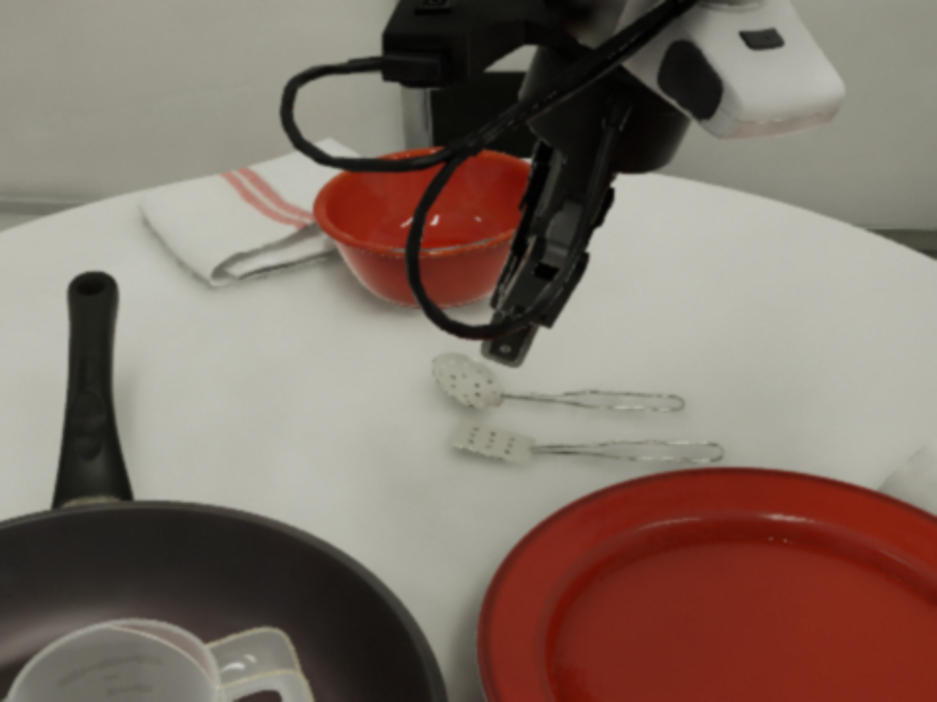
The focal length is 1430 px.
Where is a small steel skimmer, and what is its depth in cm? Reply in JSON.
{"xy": [472, 376], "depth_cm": 88.1}
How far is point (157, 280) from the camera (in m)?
1.05
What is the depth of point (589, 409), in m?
0.85
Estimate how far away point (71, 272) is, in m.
1.07
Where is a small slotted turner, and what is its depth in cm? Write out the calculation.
Location: (523, 452)
Endpoints: (453, 437), (713, 463)
Apparent size = sqrt((713 - 453)^2 + (463 - 437)^2) = 261 px
True size: about 14.4 cm
Distance from the camera = focal length * true size / apparent size = 1430 * 14.4 / 261 = 78.9 cm
